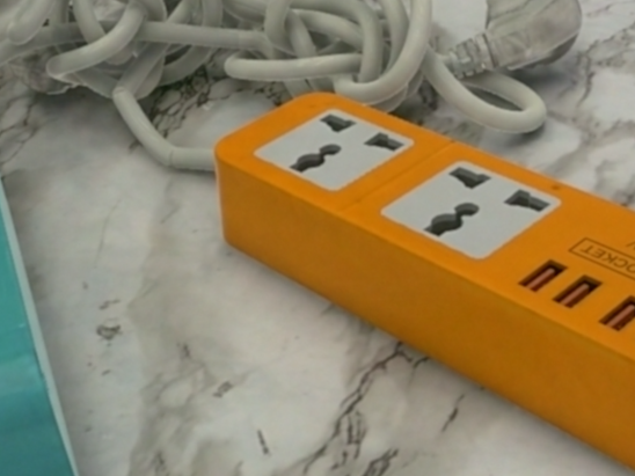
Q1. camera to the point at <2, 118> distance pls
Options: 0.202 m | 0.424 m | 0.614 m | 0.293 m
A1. 0.424 m

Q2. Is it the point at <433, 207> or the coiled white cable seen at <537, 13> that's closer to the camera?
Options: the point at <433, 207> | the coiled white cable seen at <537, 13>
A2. the point at <433, 207>

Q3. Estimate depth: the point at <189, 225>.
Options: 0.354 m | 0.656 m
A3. 0.354 m

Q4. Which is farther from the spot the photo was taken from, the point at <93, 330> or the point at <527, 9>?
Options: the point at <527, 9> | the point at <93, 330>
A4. the point at <527, 9>

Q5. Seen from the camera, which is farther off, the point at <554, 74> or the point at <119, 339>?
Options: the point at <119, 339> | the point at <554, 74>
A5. the point at <554, 74>

